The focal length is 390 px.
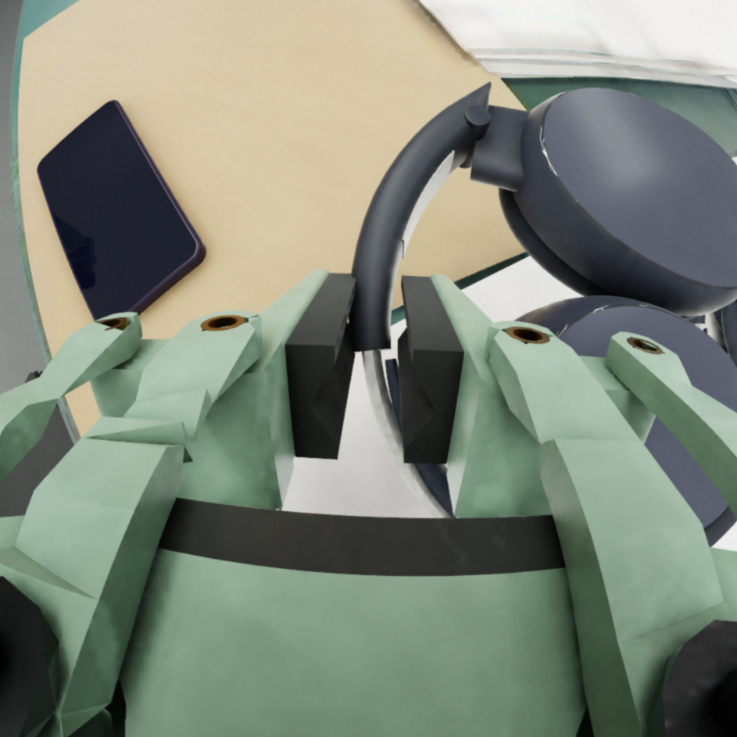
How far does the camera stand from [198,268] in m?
0.200

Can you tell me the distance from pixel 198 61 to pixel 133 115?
6.2 centimetres

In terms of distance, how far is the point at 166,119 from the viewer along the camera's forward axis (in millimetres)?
202

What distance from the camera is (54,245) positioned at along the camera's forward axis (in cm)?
19.5

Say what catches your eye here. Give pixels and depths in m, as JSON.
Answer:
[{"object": "black phone", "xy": [84, 188], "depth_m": 0.187}]

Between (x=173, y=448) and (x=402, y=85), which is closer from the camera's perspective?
(x=173, y=448)

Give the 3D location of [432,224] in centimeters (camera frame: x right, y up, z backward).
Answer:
(3.6, 8.1, -20.7)

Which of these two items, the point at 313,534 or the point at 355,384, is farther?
the point at 355,384

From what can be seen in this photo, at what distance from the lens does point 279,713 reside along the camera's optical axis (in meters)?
0.013

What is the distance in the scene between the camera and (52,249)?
19.4 cm

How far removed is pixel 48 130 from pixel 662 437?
414 millimetres

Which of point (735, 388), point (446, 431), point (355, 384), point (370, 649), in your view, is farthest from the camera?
point (355, 384)

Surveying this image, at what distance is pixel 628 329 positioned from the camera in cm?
8.3

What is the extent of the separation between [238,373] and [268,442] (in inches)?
0.54

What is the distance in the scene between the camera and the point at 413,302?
0.077m

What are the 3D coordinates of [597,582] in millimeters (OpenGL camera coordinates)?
(12, -11, -16)

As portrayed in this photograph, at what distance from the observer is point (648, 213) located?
83 mm

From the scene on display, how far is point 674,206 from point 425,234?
0.140 m
